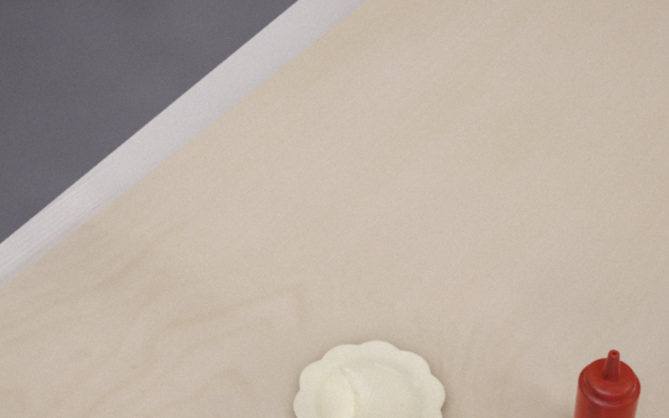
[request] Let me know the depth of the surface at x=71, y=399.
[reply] about 69.9 centimeters
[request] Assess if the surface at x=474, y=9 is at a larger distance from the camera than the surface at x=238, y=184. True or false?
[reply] true
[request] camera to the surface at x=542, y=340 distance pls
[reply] about 73.6 centimeters
